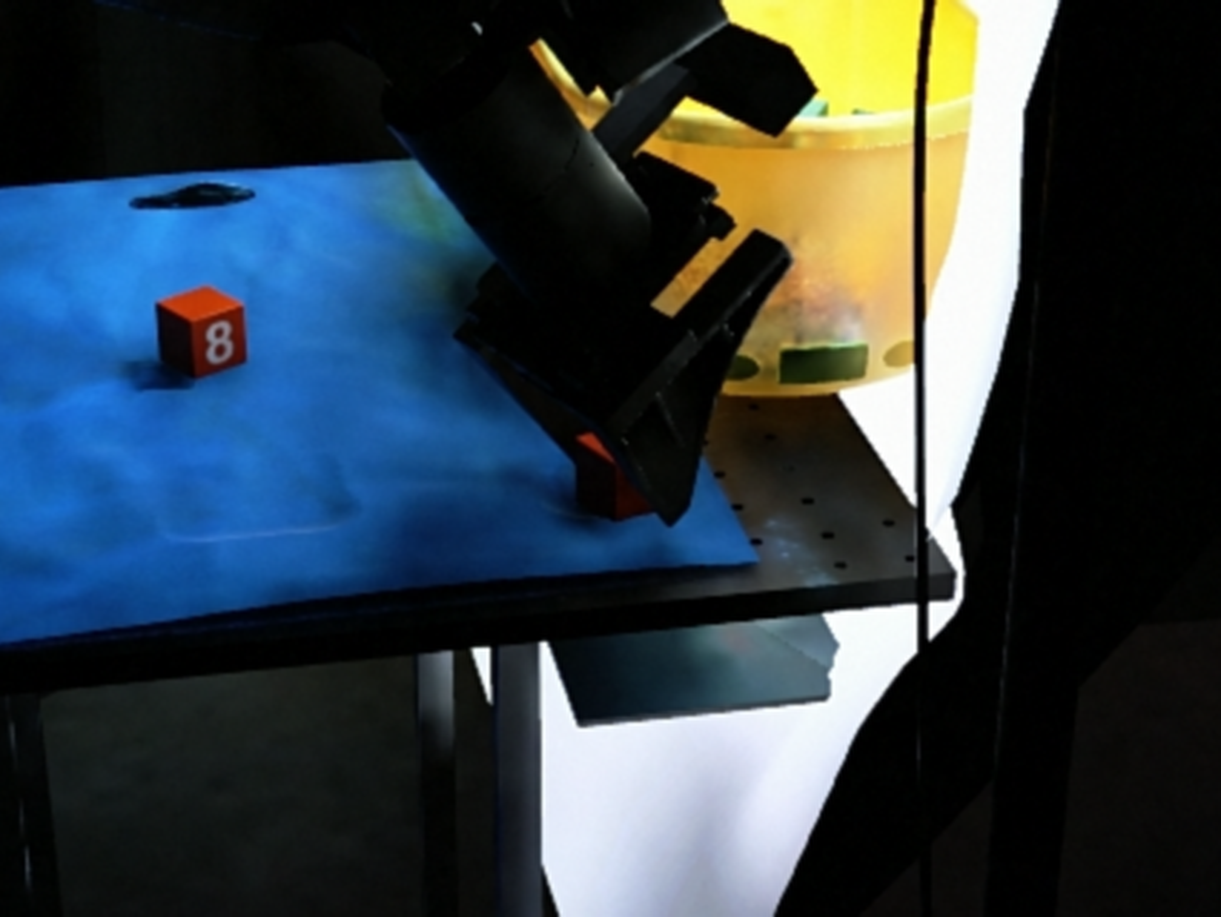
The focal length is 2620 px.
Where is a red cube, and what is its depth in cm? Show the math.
Location: (199, 339)
Edge pixels: (197, 286), (205, 375)
Size in pixels = √((205 - 197)² + (375 - 286)²) = 89 px
Actual size ≈ 4.3 cm
Depth = focal length × actual size / size in pixels = 2620 × 4.3 / 89 = 126.6 cm
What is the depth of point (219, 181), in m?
1.417
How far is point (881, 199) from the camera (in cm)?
110.4
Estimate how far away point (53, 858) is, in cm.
148.3
